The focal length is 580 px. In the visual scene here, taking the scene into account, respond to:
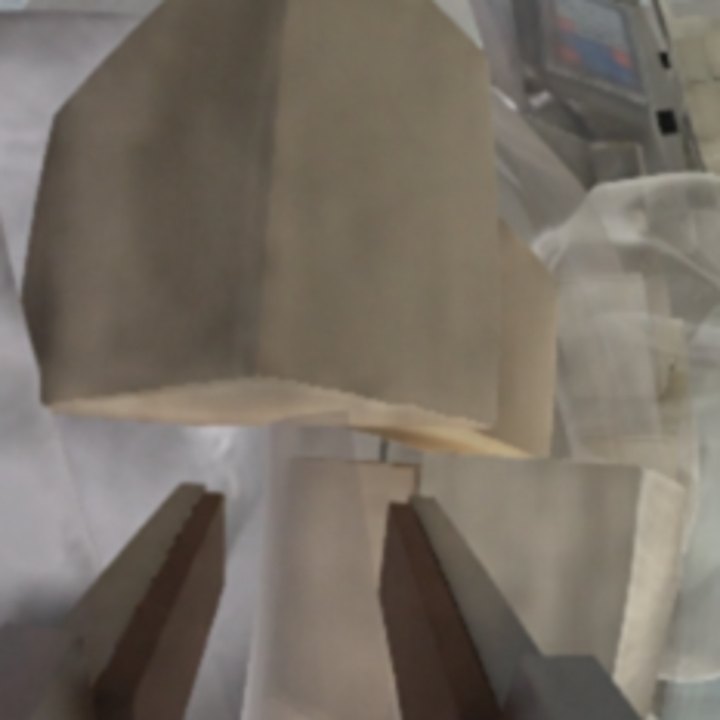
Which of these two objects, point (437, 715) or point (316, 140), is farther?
point (316, 140)

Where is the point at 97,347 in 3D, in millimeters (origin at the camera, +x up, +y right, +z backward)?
(3, -37, -76)

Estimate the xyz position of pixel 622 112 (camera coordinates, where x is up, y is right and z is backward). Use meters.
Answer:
(0.216, 0.219, -0.427)

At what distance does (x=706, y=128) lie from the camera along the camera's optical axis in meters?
0.463

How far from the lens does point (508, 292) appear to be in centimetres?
17.5

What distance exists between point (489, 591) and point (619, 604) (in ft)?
0.199

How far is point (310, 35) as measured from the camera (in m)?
0.062

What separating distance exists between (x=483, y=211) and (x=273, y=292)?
4.8 cm

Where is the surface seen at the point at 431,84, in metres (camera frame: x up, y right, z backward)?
(0.042, 0.012, -0.082)

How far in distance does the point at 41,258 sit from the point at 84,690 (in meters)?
0.094

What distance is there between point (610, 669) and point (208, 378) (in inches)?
3.60

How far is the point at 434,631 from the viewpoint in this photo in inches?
1.79

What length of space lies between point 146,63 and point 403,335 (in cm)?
6.2

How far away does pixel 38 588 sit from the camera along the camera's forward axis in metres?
0.085

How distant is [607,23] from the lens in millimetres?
442

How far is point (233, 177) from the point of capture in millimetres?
60

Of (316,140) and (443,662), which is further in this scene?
(316,140)

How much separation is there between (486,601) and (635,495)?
6.4cm

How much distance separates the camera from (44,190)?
10.8 cm

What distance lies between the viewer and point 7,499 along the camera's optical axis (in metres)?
0.083

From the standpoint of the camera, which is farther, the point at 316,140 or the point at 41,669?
the point at 316,140
